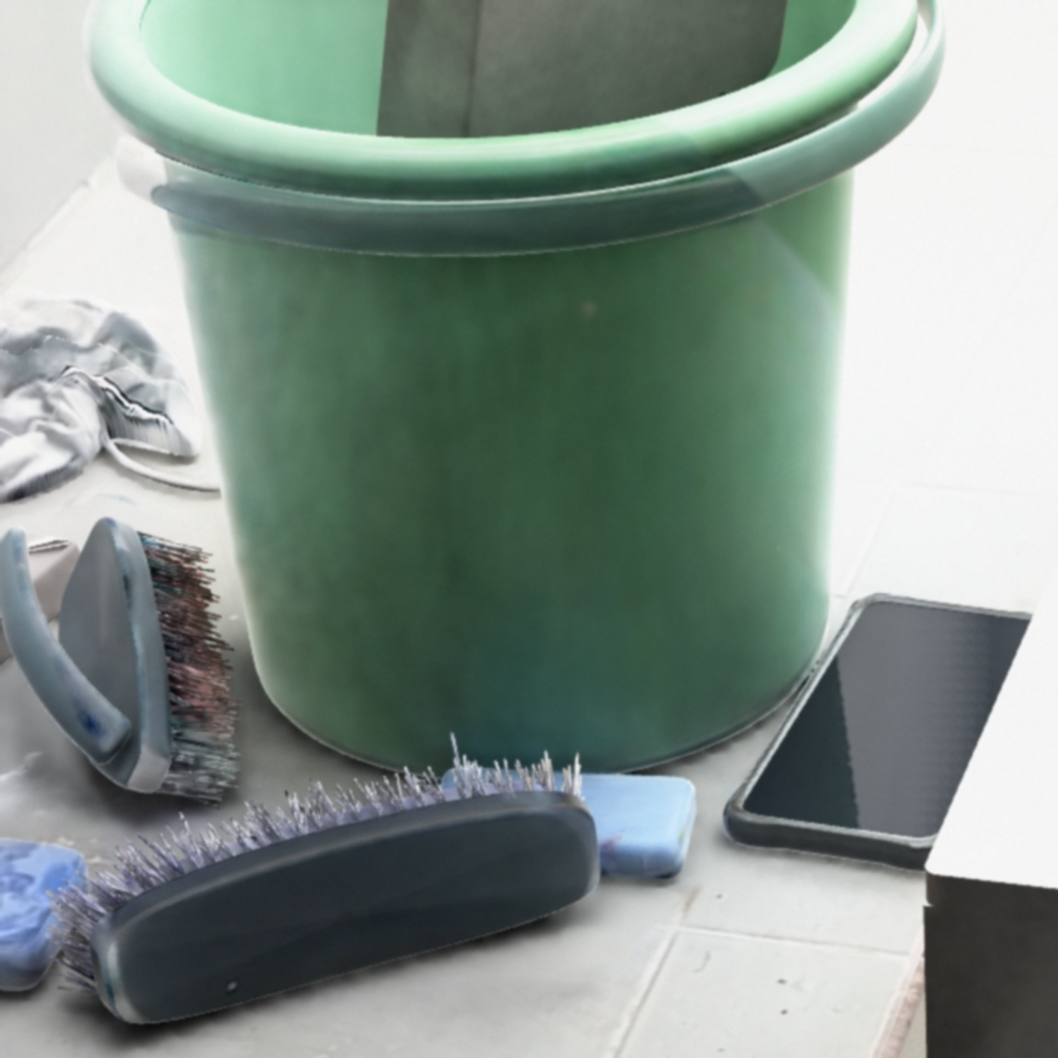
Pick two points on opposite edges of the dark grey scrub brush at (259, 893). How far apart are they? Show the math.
True span ~ 19.4 cm
Opposite edges: (62, 950), (584, 801)
Span in pixels = sqrt((584 - 62)**2 + (950 - 801)**2) = 543 px
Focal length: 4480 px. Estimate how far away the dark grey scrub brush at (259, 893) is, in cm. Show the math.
Distance = focal length * true span / span in pixels = 4480 * 19.4 / 543 = 160.1 cm
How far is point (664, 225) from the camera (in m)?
1.566
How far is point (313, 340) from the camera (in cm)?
163.5
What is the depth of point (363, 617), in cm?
169.9
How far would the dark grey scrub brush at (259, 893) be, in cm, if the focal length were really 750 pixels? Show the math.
Distance = focal length * true span / span in pixels = 750 * 19.4 / 543 = 26.8 cm
